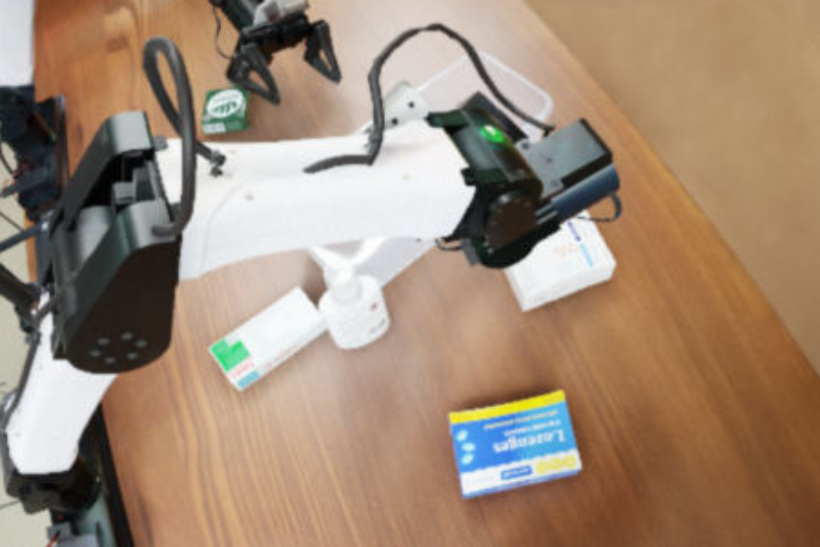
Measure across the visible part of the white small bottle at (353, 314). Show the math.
Actual span ≈ 6.1 cm
Edge pixels: (328, 327), (384, 299)
Span in pixels = √((384 − 328)² + (327 − 299)²) = 63 px
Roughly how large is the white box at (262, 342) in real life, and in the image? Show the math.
Actual span ≈ 11.8 cm
Edge pixels: (223, 369), (314, 307)
Span in pixels = √((314 − 223)² + (369 − 307)²) = 110 px
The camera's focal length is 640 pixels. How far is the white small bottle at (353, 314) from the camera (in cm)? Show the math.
Depth = focal length × actual span / span in pixels = 640 × 6.1 / 63 = 62.0 cm
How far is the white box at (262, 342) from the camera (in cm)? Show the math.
Depth = focal length × actual span / span in pixels = 640 × 11.8 / 110 = 68.7 cm
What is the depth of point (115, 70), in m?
0.996
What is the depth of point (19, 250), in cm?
174.2
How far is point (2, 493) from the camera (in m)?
1.299
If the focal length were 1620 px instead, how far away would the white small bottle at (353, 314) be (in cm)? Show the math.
Depth = focal length × actual span / span in pixels = 1620 × 6.1 / 63 = 156.9 cm
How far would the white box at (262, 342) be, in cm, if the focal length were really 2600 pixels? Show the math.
Depth = focal length × actual span / span in pixels = 2600 × 11.8 / 110 = 278.9 cm
